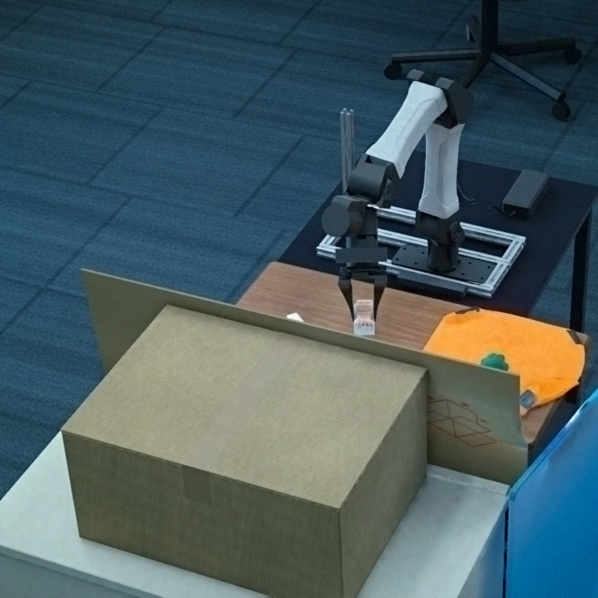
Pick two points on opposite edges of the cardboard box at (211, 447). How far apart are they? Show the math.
Real size ~ 59.6 cm
Opposite edges: (74, 413), (414, 498)
Size in the image = sqrt((414 - 74)**2 + (498 - 413)**2) = 350 px
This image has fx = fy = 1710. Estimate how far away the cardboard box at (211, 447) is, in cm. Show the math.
Depth = focal length * real size / size in the image = 1710 * 59.6 / 350 = 291.2 cm
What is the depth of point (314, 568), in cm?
271.9
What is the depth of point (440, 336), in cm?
316.3
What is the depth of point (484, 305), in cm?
333.1
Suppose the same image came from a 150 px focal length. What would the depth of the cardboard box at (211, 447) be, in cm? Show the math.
Depth = focal length * real size / size in the image = 150 * 59.6 / 350 = 25.5 cm
